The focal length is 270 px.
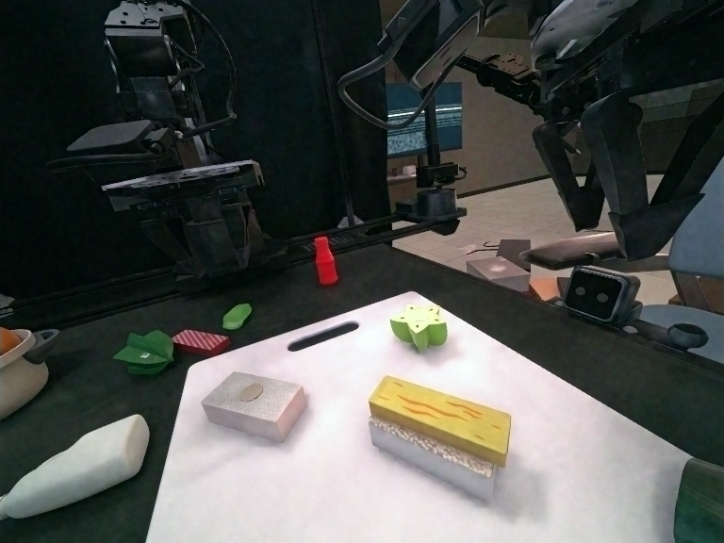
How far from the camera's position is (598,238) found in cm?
67.1

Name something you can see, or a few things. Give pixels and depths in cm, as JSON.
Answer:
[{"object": "green star", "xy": [419, 325], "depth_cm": 23.8}, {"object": "green leaf", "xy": [245, 310], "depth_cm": 38.4}, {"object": "white container", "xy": [14, 378], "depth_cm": 25.4}, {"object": "speckled block", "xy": [279, 399], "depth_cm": 19.3}, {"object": "yellow block", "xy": [479, 435], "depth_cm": 13.8}]

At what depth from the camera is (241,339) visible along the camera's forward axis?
324mm

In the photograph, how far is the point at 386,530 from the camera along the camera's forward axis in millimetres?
134

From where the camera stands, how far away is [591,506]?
13.1 centimetres

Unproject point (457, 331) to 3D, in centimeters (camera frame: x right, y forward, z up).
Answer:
(9.6, 27.4, -6.0)

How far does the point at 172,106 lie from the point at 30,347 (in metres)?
0.28

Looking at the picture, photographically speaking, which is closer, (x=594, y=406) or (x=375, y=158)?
(x=594, y=406)

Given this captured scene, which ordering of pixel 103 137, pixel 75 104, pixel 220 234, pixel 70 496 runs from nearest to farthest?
pixel 70 496, pixel 103 137, pixel 220 234, pixel 75 104

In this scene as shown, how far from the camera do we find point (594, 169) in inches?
7.25

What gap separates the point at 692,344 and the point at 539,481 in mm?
183

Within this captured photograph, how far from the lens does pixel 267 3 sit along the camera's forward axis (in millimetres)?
571

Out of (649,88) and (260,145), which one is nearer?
(649,88)

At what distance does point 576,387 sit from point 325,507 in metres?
0.19

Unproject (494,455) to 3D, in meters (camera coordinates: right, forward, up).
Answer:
(0.064, 0.131, -0.089)

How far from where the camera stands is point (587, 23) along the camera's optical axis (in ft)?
0.44

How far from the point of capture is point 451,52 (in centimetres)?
15.9

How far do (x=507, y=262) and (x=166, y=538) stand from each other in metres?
1.98
